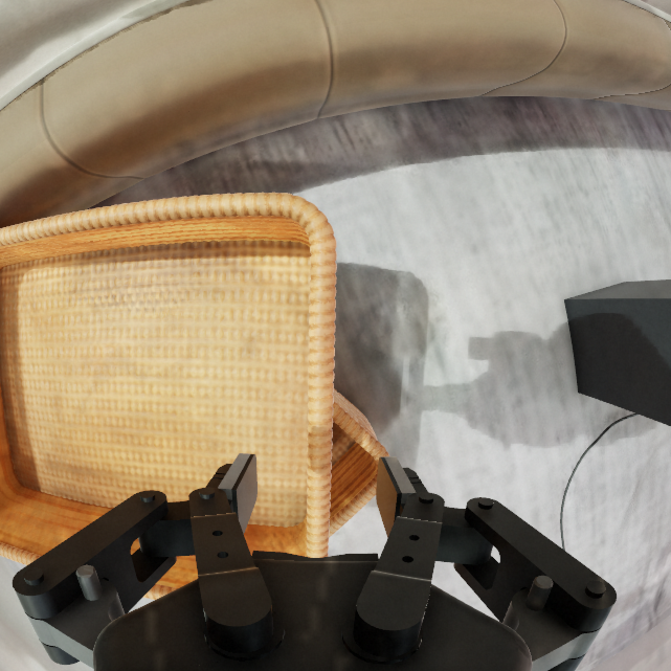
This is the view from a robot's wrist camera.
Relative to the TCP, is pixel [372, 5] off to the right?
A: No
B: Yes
B
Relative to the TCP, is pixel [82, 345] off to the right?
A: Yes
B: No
B
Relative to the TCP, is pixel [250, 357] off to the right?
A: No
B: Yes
A
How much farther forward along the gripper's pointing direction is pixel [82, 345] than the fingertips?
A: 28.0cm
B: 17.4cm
B
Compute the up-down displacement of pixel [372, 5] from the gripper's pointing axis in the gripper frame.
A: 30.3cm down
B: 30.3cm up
B
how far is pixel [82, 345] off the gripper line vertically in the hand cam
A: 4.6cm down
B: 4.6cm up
B
